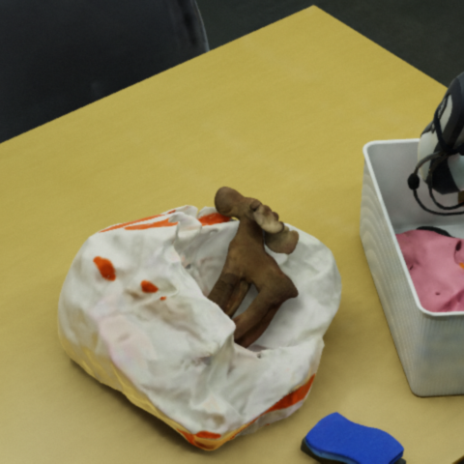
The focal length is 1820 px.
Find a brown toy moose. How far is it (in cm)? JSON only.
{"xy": [239, 278], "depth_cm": 241.2}
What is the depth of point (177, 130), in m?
2.88
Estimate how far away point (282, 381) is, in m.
2.34
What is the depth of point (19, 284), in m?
2.56
